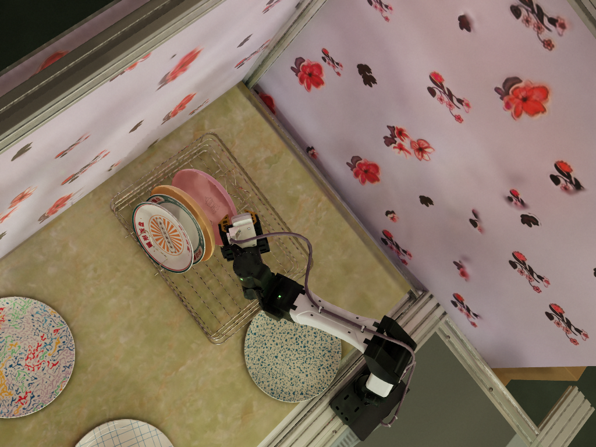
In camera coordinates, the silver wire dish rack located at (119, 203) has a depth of 164 cm.
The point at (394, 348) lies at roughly 143 cm from the camera.
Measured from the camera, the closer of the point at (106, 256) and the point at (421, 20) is the point at (421, 20).
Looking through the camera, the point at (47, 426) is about 155 cm away.
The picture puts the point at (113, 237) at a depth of 167 cm.
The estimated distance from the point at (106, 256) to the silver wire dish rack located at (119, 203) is 13 cm.
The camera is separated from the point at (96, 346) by 161 cm.
